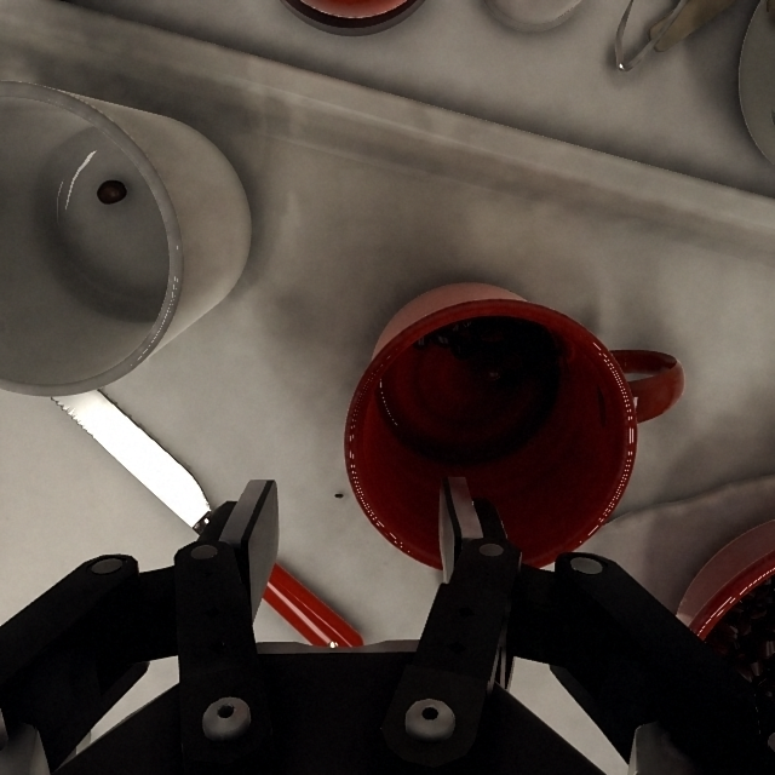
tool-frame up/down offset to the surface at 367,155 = 9.3 centimeters up
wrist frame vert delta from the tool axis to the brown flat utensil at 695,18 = 14.0 centimeters up
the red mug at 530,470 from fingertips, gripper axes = 6.4 centimeters right, 2.5 centimeters down, 7.9 centimeters forward
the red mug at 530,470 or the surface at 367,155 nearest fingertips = the red mug at 530,470
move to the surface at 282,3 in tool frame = 3.0 centimeters left, 14.6 centimeters up, 10.9 centimeters forward
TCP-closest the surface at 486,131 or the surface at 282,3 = the surface at 486,131
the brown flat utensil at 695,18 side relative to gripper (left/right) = right
